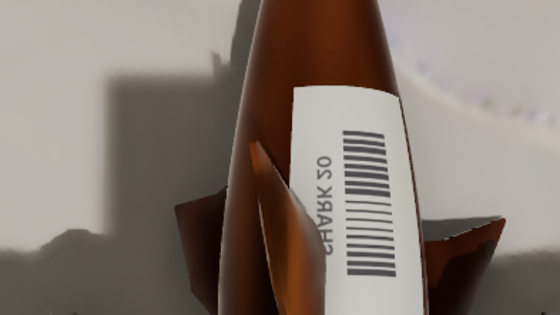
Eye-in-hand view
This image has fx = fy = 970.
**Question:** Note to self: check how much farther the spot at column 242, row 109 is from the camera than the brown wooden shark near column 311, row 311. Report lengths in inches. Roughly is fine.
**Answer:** 1

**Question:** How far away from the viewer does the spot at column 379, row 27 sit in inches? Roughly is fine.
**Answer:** 7

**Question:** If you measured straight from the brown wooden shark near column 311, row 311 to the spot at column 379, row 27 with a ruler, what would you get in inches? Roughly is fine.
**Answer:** 2

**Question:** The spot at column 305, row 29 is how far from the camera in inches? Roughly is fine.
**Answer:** 7

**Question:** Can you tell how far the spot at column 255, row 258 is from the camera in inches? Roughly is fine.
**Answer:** 6

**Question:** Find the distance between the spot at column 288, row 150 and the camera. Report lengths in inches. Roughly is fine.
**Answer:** 6

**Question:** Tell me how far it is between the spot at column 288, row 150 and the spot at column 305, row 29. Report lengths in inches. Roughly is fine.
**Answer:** 1

